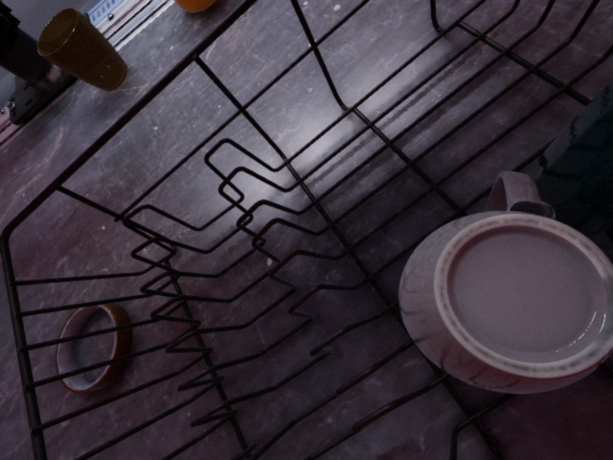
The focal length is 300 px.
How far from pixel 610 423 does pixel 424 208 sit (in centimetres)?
16.7

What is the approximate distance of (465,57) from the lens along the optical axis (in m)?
0.264

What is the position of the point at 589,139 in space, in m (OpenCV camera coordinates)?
(0.128, -0.041, 0.137)

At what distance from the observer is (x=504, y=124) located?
23.8cm

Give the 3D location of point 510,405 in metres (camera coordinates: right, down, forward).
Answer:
(0.130, 0.112, 0.191)

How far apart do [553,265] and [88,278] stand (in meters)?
0.302

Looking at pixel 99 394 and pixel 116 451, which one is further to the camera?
pixel 99 394

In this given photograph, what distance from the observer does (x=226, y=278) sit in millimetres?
288

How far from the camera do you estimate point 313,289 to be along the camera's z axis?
167mm

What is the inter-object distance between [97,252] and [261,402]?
0.881 ft

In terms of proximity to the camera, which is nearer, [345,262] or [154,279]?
[154,279]

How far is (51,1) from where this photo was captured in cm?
58.4

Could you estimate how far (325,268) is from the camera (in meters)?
0.257

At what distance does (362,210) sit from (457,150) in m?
0.089

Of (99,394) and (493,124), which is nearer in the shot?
(493,124)

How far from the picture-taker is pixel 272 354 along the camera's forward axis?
25.3 cm

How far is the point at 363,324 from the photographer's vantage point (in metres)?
0.179
